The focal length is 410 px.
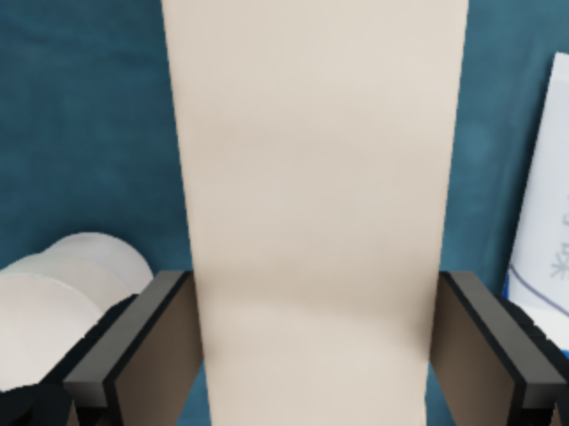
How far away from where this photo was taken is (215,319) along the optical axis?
8.7 centimetres

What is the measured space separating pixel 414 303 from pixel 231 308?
0.126 feet

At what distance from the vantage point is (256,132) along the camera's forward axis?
75 mm

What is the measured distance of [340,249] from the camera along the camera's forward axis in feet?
0.262

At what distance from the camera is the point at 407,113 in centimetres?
7.2

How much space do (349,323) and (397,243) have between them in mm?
20

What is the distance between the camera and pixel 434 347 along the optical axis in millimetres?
83

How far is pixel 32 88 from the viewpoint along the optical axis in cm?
16.9

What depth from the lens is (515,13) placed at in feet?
0.479

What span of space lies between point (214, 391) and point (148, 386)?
0.111ft

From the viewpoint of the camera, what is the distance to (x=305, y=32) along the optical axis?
69 millimetres

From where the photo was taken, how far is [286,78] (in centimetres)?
7.2

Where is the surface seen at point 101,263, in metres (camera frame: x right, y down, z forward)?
(-0.068, 0.020, 0.162)

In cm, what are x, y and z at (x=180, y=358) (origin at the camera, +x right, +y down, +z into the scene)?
(-1.9, 2.7, 7.7)

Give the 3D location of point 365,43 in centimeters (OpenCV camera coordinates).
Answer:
(1.4, -2.8, 6.9)

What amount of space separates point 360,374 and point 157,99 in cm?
12.9

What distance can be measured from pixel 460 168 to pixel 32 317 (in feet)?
0.546
